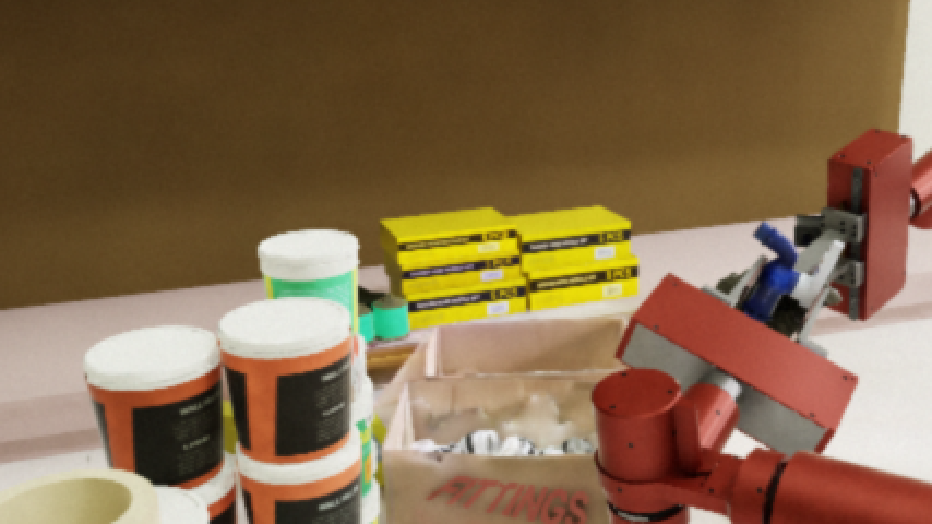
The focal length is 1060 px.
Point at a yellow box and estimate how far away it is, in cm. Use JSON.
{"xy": [435, 276], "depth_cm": 166.6}
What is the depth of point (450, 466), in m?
1.21
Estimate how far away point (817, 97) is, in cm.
219.7
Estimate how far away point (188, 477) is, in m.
0.90
